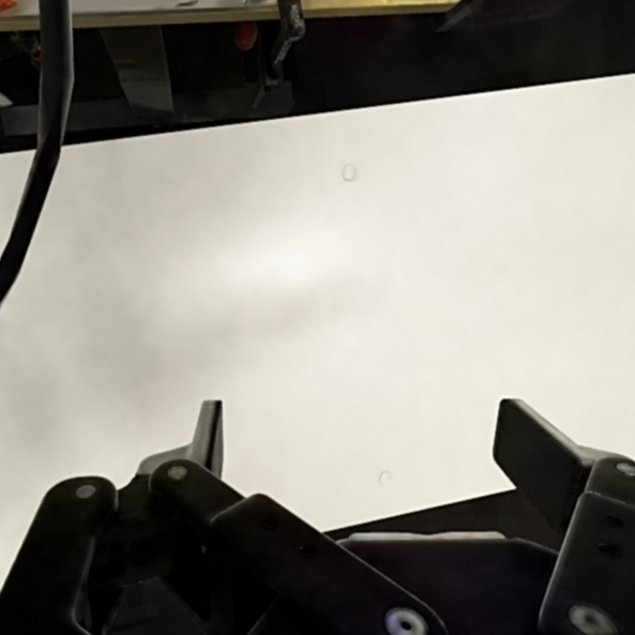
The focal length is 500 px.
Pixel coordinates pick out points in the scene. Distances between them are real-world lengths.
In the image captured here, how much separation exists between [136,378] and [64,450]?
69 mm

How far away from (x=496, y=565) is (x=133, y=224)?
0.923 feet

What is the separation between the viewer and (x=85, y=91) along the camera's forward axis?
97.3 centimetres

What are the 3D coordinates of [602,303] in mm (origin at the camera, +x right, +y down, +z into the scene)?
(211, -11, 401)

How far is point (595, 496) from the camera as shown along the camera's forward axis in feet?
0.332

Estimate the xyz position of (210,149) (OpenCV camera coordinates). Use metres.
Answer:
(-0.070, -0.108, 0.310)

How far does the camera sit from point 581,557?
8.5 centimetres

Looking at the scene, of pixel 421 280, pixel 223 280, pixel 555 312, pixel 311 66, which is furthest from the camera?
pixel 311 66

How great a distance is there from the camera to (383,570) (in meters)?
0.087

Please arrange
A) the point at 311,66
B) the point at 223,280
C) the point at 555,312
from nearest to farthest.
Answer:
the point at 223,280, the point at 555,312, the point at 311,66

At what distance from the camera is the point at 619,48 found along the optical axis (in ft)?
4.583

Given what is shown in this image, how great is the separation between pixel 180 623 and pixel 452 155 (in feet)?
4.544

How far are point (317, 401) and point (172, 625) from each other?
49.09 inches

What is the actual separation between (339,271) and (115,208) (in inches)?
6.07

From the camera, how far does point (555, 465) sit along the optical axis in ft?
0.441

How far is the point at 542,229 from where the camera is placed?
1.241 feet

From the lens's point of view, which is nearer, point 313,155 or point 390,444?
point 313,155

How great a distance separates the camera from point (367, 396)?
36.6 cm

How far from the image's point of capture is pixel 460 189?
357 millimetres

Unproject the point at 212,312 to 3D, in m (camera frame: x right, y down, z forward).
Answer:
(-0.072, -0.004, 0.327)

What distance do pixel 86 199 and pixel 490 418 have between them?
1.077 ft

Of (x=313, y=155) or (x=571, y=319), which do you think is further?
(x=571, y=319)
